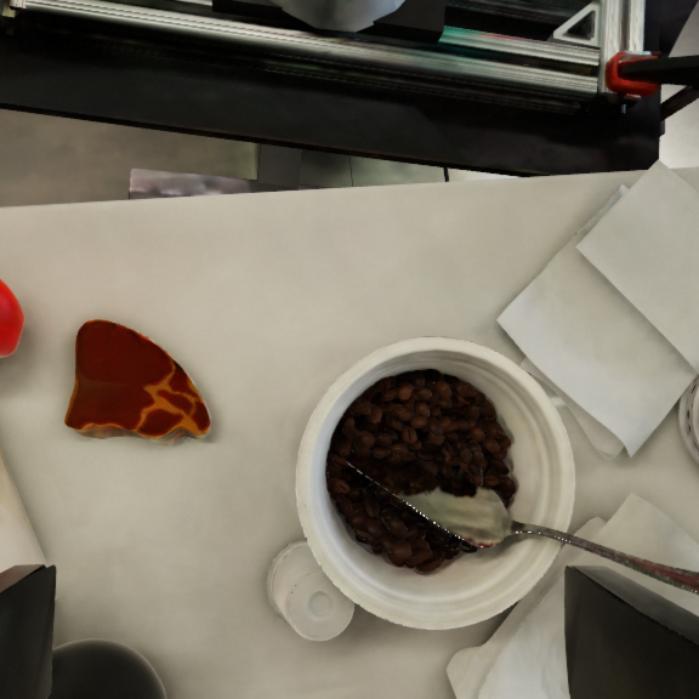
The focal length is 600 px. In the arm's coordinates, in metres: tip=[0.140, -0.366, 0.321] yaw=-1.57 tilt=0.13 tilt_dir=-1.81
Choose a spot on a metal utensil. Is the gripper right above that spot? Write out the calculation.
Metal utensil: pixel (438, 499)
Where the gripper would land: (257, 454)
Offset right in the picture ≈ 0.102 m
Offset up in the picture ≈ -0.023 m
Picture right, in the arm's axes = (cos(yaw), sin(yaw)) = (cos(-1.57), sin(-1.57)) = (0.001, -1.000)
Picture up, in the arm's axes = (-sin(yaw), cos(yaw)) = (1.000, 0.001)
Move = offset right × picture right + offset up × picture up = 0.102 × (0.001, -1.000) + (-0.023) × (1.000, 0.001) = (-0.023, -0.102) m
Target = tip + move = (0.140, -0.366) + (-0.023, -0.102) = (0.117, -0.468) m
Length of the move = √((-0.023)² + (-0.102)²) = 0.105 m
Lined up (within 0.02 m)? 0.105 ≥ 0.02, so no
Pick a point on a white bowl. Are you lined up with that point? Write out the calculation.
White bowl: pixel (524, 556)
Where the gripper would land: (257, 454)
Offset right in the picture ≈ 0.147 m
Offset up in the picture ≈ -0.053 m
Picture right, in the arm's axes = (cos(yaw), sin(yaw)) = (cos(-1.57), sin(-1.57)) = (0.001, -1.000)
Picture up, in the arm's axes = (-sin(yaw), cos(yaw)) = (1.000, 0.001)
Move = offset right × picture right + offset up × picture up = 0.147 × (0.001, -1.000) + (-0.053) × (1.000, 0.001) = (-0.053, -0.147) m
Target = tip + move = (0.140, -0.366) + (-0.053, -0.147) = (0.087, -0.513) m
Length of the move = √((-0.053)² + (-0.147)²) = 0.156 m
Lined up (within 0.02 m)? 0.156 ≥ 0.02, so no
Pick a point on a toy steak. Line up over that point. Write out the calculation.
Toy steak: pixel (124, 375)
Where the gripper would land: (257, 454)
Offset right in the picture ≈ -0.078 m
Offset up in the picture ≈ 0.048 m
Picture right, in the arm's axes = (cos(yaw), sin(yaw)) = (cos(-1.57), sin(-1.57)) = (0.001, -1.000)
Picture up, in the arm's axes = (-sin(yaw), cos(yaw)) = (1.000, 0.001)
Move = offset right × picture right + offset up × picture up = -0.078 × (0.001, -1.000) + 0.048 × (1.000, 0.001) = (0.048, 0.078) m
Target = tip + move = (0.140, -0.366) + (0.048, 0.078) = (0.188, -0.288) m
Length of the move = √(0.048² + 0.078²) = 0.092 m
Lined up to begin with (within 0.02 m)? 0.092 ≥ 0.02, so no
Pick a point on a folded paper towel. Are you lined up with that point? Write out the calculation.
Folded paper towel: pixel (653, 296)
Where the gripper would land: (257, 454)
Offset right in the picture ≈ 0.250 m
Offset up in the picture ≈ 0.098 m
Picture right, in the arm's axes = (cos(yaw), sin(yaw)) = (cos(-1.57), sin(-1.57)) = (0.001, -1.000)
Picture up, in the arm's axes = (-sin(yaw), cos(yaw)) = (1.000, 0.001)
Move = offset right × picture right + offset up × picture up = 0.250 × (0.001, -1.000) + 0.098 × (1.000, 0.001) = (0.098, -0.250) m
Target = tip + move = (0.140, -0.366) + (0.098, -0.250) = (0.238, -0.616) m
Length of the move = √(0.098² + (-0.250)²) = 0.269 m
Lined up (within 0.02 m)? 0.269 ≥ 0.02, so no
